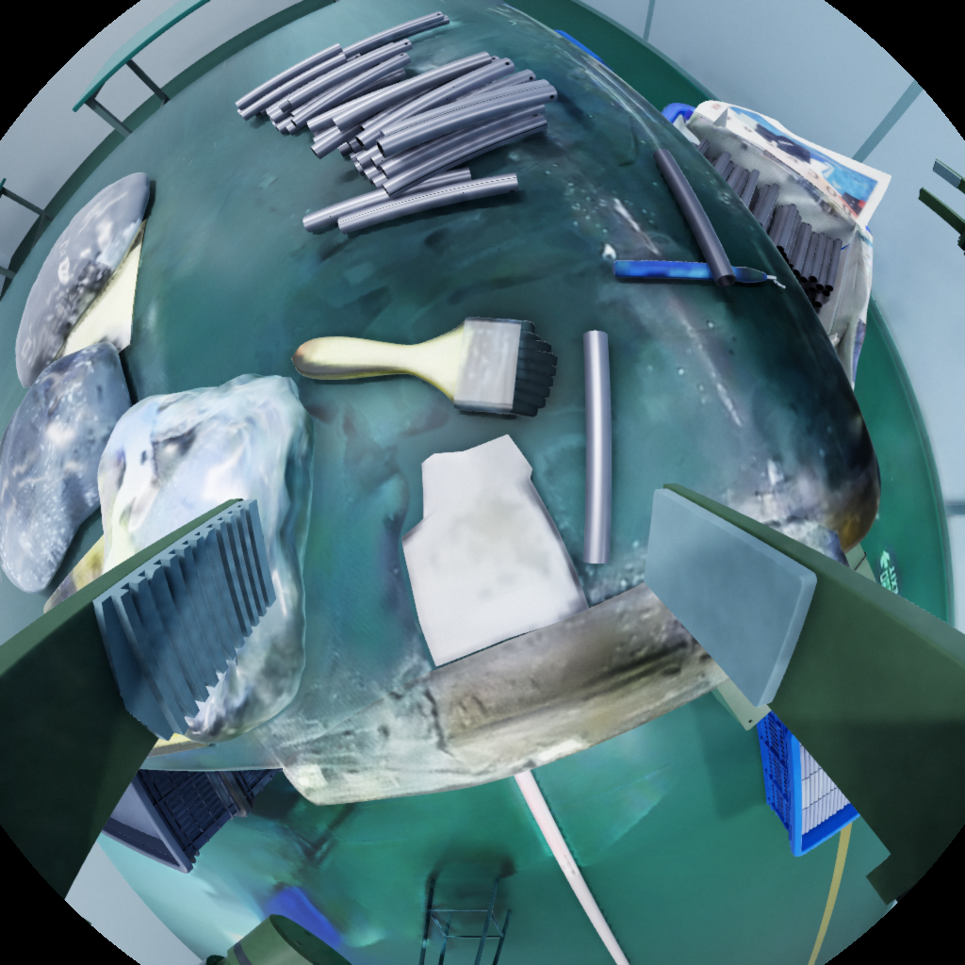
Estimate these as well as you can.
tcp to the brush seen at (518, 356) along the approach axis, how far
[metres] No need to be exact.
0.17 metres more.
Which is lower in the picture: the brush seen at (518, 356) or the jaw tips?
In the picture, the jaw tips appear lower than the brush seen at (518, 356).
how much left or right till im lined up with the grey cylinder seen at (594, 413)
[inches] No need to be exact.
Maybe 3 inches right.
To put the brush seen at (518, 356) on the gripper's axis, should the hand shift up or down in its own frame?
The gripper should go up.
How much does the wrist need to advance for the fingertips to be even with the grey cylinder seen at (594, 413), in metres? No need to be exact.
The grey cylinder seen at (594, 413): 0.15 metres.
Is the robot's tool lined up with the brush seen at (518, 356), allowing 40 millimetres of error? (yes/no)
no
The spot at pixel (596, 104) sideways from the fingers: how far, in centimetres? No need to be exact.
For the spot at pixel (596, 104): 13 centimetres right.
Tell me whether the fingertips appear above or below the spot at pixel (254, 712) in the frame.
The fingertips appear above the spot at pixel (254, 712) in the frame.
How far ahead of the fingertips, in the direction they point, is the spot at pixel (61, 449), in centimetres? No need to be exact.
I'd say 18 centimetres.
